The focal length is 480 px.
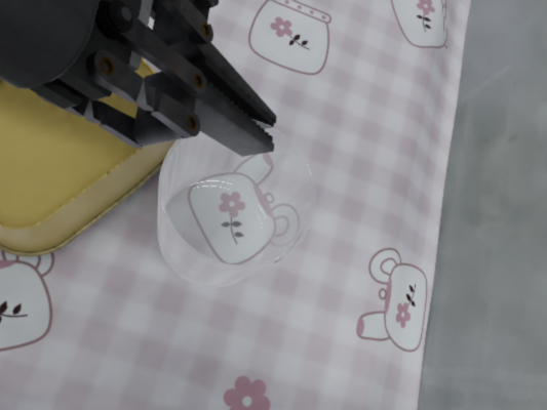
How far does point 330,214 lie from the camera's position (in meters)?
0.412

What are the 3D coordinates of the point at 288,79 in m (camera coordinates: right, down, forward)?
(0.014, -0.115, 0.438)

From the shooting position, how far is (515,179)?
151.1 centimetres

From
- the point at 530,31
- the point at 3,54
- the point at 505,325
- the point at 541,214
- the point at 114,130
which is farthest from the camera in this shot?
the point at 530,31

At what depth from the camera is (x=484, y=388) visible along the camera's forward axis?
4.195ft

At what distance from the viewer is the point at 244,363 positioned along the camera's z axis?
35.6 centimetres

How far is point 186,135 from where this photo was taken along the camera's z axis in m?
0.188

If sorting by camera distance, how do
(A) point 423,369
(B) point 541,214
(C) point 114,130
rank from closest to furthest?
(C) point 114,130, (A) point 423,369, (B) point 541,214

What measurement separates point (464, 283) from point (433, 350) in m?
0.215

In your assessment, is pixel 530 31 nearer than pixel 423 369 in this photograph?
No

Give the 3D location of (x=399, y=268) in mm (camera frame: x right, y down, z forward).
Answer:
(111, 55, 422)

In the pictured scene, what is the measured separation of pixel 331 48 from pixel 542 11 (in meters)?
1.700

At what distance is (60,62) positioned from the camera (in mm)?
139

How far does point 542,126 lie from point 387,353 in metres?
1.499

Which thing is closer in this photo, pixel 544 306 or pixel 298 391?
pixel 298 391

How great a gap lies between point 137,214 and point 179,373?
0.400 feet

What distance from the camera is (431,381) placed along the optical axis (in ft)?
4.073

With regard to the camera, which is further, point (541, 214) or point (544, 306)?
point (541, 214)

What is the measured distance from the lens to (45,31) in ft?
0.432

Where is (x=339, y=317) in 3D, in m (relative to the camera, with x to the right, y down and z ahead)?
(0.053, 0.091, 0.388)

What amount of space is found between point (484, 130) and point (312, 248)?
1331 millimetres

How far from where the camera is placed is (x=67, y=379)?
0.320 metres

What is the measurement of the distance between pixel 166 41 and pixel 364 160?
10.53 inches
